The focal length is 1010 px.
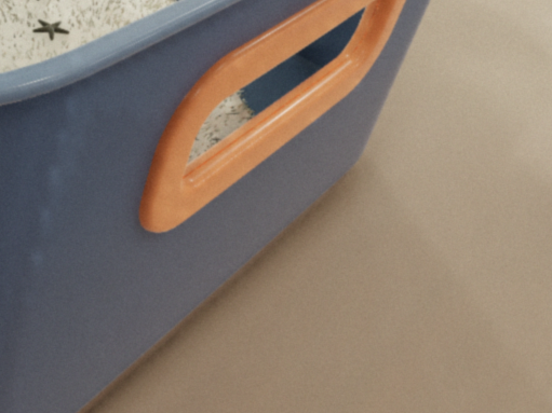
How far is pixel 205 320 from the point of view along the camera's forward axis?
0.22m

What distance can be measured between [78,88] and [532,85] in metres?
0.24

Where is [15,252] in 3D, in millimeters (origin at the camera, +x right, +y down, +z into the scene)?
(-33, 6, 127)

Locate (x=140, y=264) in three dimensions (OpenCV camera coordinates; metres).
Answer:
(-0.022, 0.010, 0.166)

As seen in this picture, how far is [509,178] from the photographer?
284 mm

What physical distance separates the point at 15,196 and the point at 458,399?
0.416ft

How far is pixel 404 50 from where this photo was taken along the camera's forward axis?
237mm

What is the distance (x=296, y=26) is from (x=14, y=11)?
67mm

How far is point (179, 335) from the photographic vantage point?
21.2cm

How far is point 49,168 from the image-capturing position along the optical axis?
12.0 cm

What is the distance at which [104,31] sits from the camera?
19.7 centimetres

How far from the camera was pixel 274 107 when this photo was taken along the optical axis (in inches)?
7.23

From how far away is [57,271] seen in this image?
0.458 ft

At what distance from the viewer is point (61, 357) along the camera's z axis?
0.525 ft

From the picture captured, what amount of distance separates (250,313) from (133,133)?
95 mm

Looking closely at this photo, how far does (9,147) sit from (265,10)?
50mm

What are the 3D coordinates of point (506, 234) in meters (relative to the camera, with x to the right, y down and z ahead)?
(0.058, 0.007, 0.264)

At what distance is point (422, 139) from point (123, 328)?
13.8 centimetres
